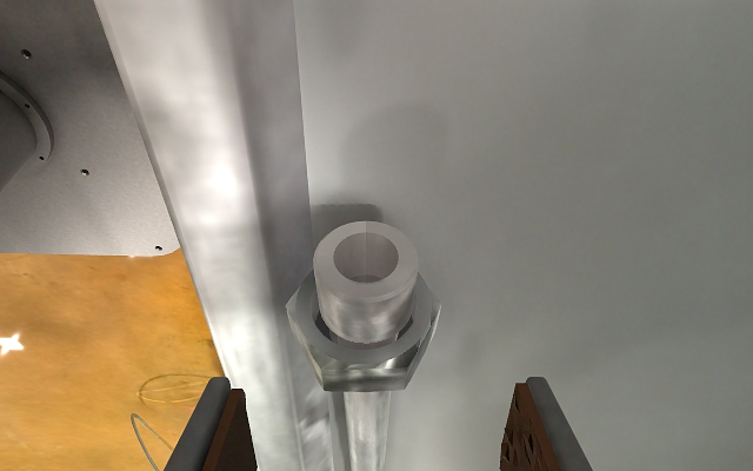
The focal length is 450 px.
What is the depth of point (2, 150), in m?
0.58
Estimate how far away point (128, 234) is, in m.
0.81
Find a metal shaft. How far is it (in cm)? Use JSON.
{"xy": [351, 259], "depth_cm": 13.6}
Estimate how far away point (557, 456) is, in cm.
7.4
